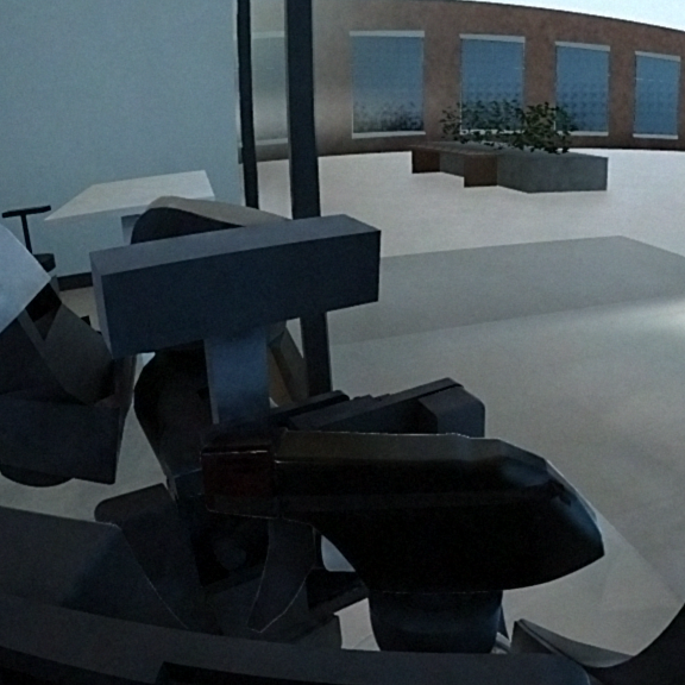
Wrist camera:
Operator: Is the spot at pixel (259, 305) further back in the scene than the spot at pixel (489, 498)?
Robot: yes
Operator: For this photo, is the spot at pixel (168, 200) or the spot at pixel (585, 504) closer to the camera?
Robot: the spot at pixel (585, 504)
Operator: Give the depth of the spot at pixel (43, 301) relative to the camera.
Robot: 267 millimeters
